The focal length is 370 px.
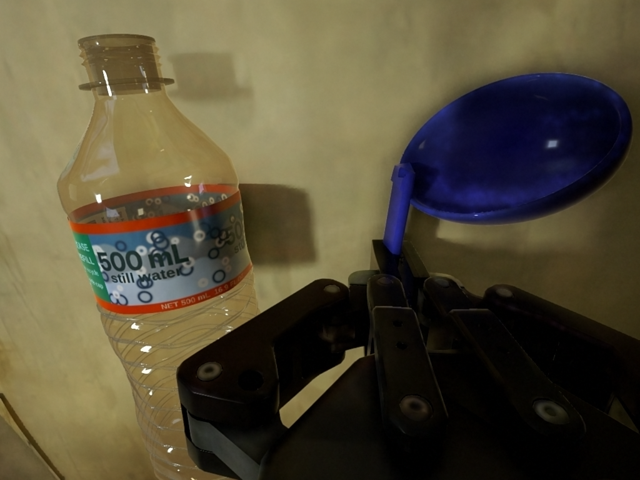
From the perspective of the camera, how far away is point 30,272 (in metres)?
0.21

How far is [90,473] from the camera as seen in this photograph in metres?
0.27

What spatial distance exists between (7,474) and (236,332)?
31.4cm

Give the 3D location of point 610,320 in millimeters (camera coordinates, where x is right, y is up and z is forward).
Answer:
(145, -40, 185)

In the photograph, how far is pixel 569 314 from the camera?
0.356 feet

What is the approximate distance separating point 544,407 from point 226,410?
0.06 meters

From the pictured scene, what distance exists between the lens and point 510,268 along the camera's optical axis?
18.0cm

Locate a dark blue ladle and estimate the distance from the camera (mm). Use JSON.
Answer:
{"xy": [514, 174], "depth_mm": 150}

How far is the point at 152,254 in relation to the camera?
0.419ft

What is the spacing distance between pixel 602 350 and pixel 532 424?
0.148 feet

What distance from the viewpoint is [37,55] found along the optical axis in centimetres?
16.2

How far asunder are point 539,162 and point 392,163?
0.06m

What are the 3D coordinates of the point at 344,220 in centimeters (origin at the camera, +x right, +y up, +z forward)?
(1.2, 0.9, 17.8)

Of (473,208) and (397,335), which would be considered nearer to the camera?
(397,335)

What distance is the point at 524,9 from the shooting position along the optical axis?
5.50 inches

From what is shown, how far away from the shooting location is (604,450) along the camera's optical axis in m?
0.07

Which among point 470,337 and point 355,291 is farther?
point 355,291

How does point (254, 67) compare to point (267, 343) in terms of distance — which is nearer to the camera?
point (267, 343)
